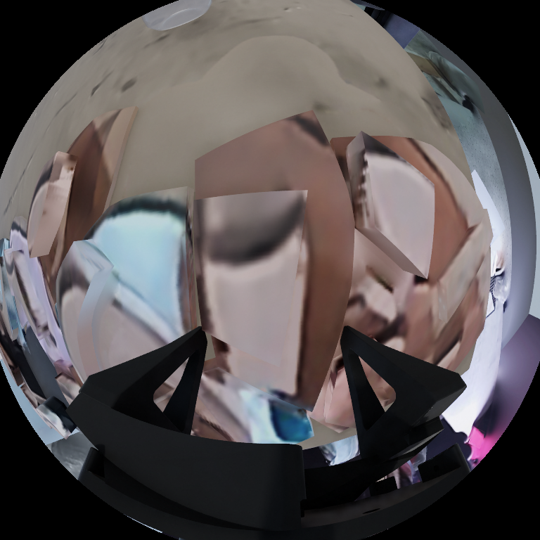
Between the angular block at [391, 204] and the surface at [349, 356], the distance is 0.084m.
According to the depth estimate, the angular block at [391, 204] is 0.077m from the camera.
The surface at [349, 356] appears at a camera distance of 0.098m.
